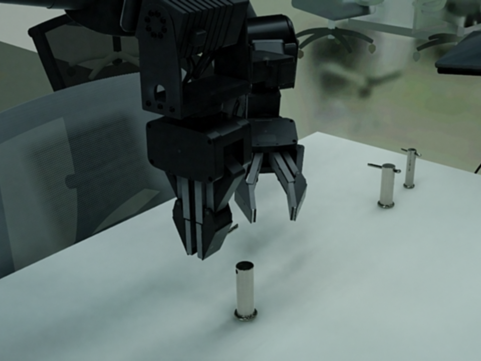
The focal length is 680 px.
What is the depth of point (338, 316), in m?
0.76
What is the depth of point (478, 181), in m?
1.11
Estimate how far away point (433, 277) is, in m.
0.84
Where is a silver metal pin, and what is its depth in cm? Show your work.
Position in the image: (243, 308)
Endpoints: (245, 261), (245, 321)
Size in pixels = 321 - 261 = 60 px
Physical size ≈ 6.7 cm
Distance from the camera = focal length * physical size / size in pixels = 680 * 6.7 / 60 = 75.9 cm
